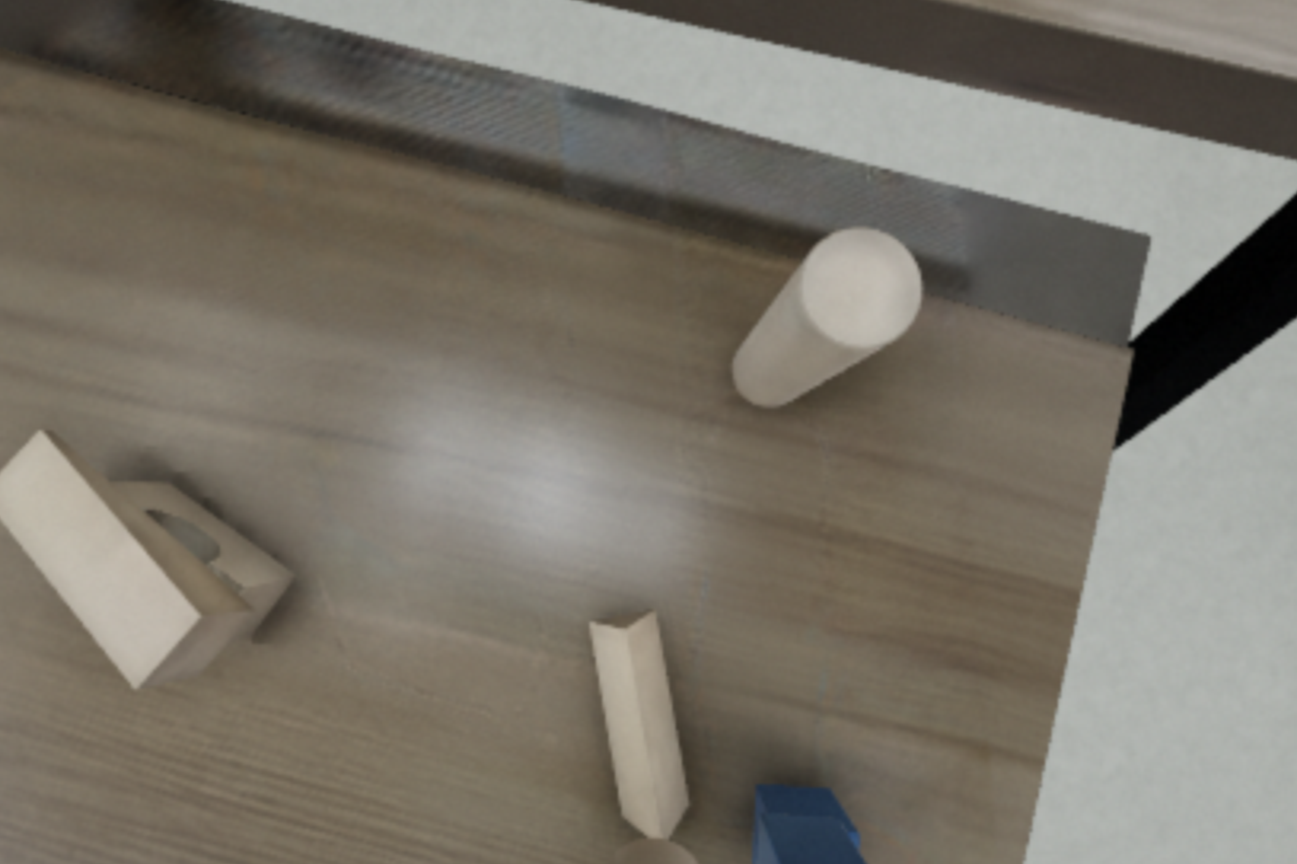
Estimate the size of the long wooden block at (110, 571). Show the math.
Physical size ≈ 9.5 cm
Opposite edges: (0, 472), (209, 661)
Apparent size = √((209 − 0)² + (661 − 472)²) = 282 px
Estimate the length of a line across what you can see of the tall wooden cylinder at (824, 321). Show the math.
Physical size ≈ 2.9 cm
Opposite edges: (795, 271), (850, 366)
Apparent size = √((850 − 795)² + (366 − 271)²) = 110 px
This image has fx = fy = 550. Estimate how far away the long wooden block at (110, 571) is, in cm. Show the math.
Depth = focal length × physical size / apparent size = 550 × 9.5 / 282 = 18.5 cm
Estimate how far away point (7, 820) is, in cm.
20.8
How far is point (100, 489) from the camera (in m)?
0.180
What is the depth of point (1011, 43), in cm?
9.2
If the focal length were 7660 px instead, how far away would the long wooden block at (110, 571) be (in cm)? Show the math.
Depth = focal length × physical size / apparent size = 7660 × 9.5 / 282 = 258.0 cm
